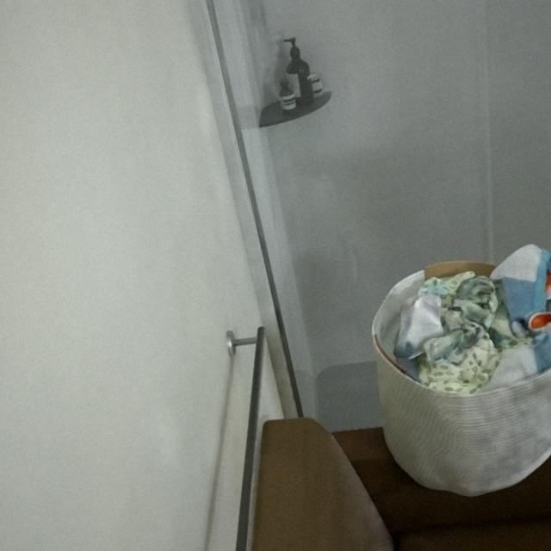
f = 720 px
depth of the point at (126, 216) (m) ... 0.89
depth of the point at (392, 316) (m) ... 1.64
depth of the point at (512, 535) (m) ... 1.67
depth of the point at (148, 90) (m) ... 1.07
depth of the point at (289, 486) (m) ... 1.41
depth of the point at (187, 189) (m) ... 1.23
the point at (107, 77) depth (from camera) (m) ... 0.89
